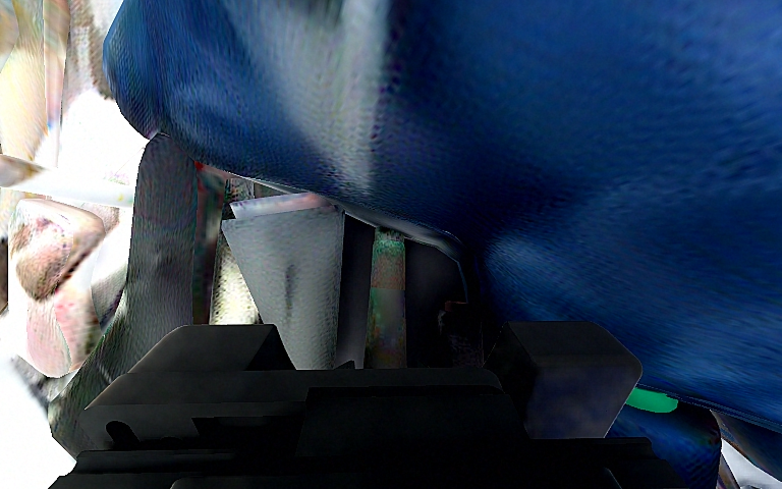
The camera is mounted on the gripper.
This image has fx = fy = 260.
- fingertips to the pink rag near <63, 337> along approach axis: 0.03 metres.
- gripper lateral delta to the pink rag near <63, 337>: 0.21 metres left.
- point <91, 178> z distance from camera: 0.16 metres.
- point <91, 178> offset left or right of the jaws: 0.17 metres left.
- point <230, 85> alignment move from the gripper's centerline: 0.06 metres left / 0.14 metres up.
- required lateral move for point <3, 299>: Left.
